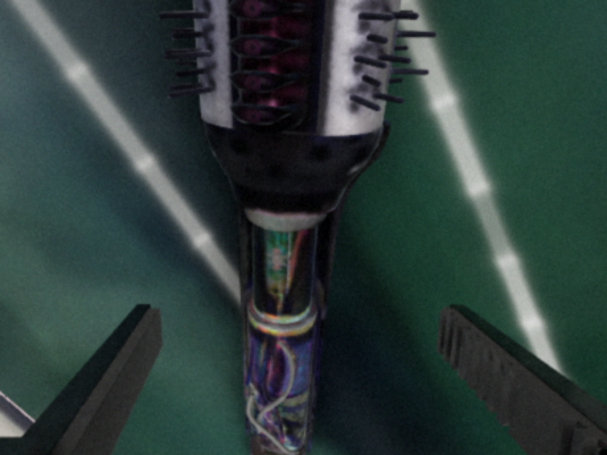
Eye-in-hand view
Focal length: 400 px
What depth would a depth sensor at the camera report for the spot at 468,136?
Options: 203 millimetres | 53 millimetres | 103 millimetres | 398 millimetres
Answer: 203 millimetres
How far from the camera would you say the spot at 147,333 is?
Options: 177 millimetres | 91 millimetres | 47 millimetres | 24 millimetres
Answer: 91 millimetres
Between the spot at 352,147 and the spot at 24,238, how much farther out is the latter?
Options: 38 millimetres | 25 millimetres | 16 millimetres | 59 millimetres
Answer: 59 millimetres
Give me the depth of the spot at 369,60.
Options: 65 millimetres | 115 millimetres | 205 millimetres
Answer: 115 millimetres
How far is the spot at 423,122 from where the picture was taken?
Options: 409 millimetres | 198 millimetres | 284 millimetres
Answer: 198 millimetres
